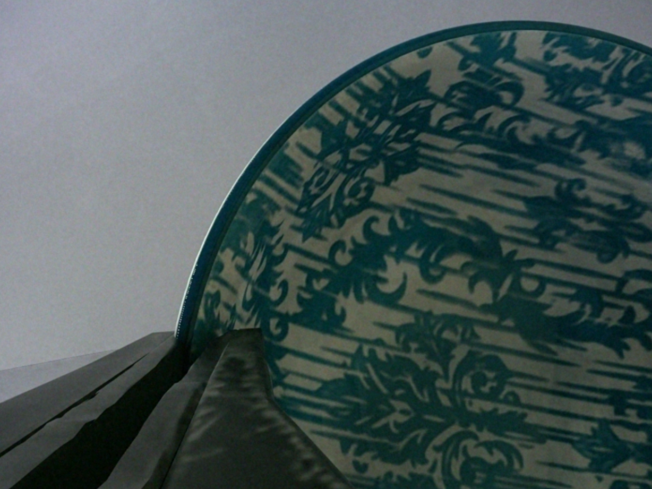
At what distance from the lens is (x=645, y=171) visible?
13.8 cm

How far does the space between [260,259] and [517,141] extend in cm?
5.6

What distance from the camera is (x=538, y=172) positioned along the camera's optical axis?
14.4cm

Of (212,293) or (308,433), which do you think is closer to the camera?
(212,293)

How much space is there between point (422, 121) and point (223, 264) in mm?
48

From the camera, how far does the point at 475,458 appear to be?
0.15m

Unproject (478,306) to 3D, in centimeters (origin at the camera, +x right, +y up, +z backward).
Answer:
(3.2, -1.3, -15.5)

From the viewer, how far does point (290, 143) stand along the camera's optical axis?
0.332 feet

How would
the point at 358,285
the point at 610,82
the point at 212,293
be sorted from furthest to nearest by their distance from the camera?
the point at 358,285 > the point at 610,82 > the point at 212,293

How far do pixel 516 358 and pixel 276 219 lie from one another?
70mm

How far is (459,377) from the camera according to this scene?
152mm

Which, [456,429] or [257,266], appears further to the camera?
[456,429]

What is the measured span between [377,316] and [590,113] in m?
0.06

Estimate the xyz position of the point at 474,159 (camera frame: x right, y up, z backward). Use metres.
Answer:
(0.028, 0.016, -0.141)

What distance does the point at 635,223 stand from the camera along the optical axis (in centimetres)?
14.6

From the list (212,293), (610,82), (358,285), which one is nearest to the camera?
(212,293)

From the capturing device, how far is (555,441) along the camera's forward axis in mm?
152

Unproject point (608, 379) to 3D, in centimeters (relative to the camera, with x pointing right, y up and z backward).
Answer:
(5.9, -2.8, -15.3)

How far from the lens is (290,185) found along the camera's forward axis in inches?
4.27

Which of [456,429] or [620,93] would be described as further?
[456,429]

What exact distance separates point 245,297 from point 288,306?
0.065 ft

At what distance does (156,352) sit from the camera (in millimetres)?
82

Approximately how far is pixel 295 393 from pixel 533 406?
0.173 ft
